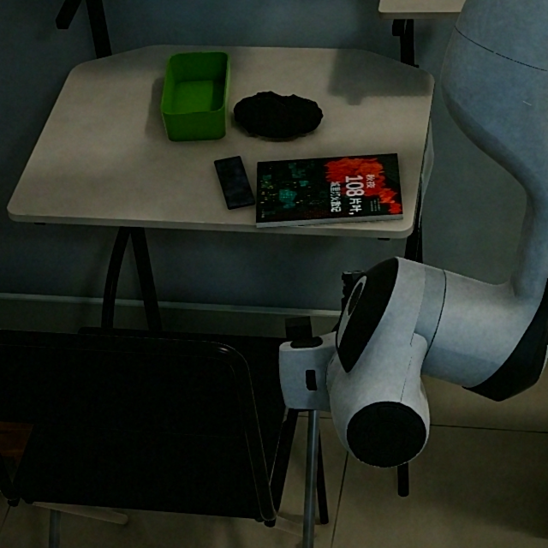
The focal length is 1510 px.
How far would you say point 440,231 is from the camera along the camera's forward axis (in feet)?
9.085

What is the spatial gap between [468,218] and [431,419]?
0.391 m

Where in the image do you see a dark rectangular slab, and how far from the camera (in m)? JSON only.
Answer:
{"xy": [233, 183], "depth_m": 2.242}

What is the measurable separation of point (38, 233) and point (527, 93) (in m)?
1.850

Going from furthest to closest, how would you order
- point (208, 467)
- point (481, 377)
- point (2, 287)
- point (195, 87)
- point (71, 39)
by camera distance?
point (2, 287)
point (71, 39)
point (195, 87)
point (208, 467)
point (481, 377)

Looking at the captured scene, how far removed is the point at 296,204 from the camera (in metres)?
2.187

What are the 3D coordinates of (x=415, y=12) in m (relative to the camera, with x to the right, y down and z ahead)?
(0.210, -0.388, 2.232)

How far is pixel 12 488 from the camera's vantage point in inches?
84.89

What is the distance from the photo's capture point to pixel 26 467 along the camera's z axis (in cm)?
222.2

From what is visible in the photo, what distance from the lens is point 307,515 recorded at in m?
2.360

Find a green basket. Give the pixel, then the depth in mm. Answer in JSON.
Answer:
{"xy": [188, 77], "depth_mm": 2458}

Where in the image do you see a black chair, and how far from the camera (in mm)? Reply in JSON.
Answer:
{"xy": [158, 453], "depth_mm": 2197}

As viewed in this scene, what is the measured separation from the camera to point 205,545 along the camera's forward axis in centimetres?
265.7

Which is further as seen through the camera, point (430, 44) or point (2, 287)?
point (2, 287)

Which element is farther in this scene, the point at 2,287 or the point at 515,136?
the point at 2,287

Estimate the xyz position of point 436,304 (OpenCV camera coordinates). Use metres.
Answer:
(0.141, 0.026, 1.311)

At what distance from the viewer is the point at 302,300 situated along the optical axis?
2.945 meters

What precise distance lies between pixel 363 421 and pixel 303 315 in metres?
1.653

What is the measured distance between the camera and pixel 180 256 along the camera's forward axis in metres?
2.920

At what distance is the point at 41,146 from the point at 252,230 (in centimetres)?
40.2
